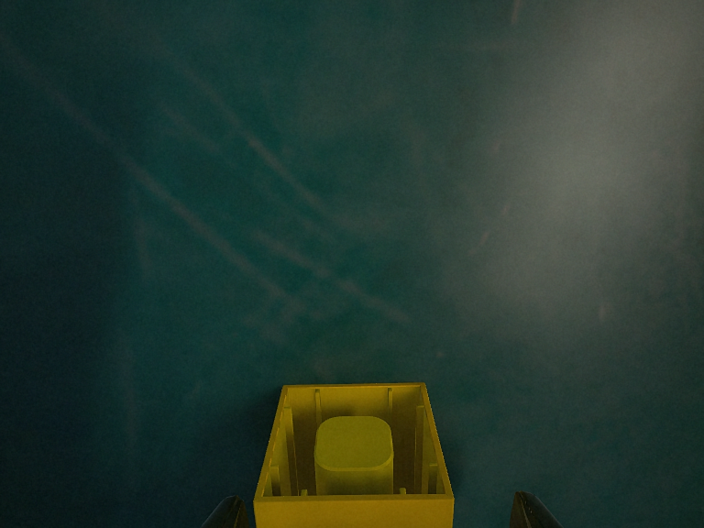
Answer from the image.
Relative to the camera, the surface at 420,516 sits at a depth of 72 millimetres.
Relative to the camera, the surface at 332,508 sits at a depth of 71 millimetres.
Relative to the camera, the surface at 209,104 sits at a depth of 81 millimetres.
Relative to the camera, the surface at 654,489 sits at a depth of 110 millimetres.
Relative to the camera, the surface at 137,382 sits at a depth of 101 millimetres.
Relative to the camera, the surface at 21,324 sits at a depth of 96 millimetres.
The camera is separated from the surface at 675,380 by 100 millimetres.
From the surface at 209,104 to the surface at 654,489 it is 134 millimetres.
